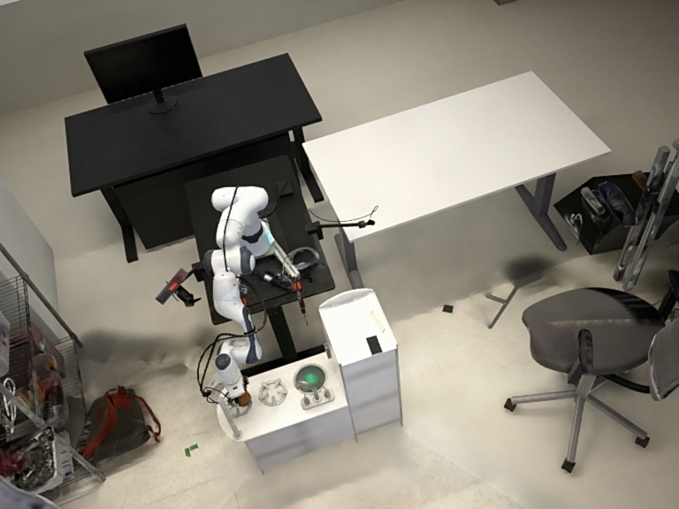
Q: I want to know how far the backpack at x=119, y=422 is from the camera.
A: Approx. 3.28 m
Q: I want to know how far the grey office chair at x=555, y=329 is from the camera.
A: Approx. 2.95 m
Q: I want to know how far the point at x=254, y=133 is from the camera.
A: Approx. 3.74 m
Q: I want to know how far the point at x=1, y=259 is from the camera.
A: Approx. 3.34 m
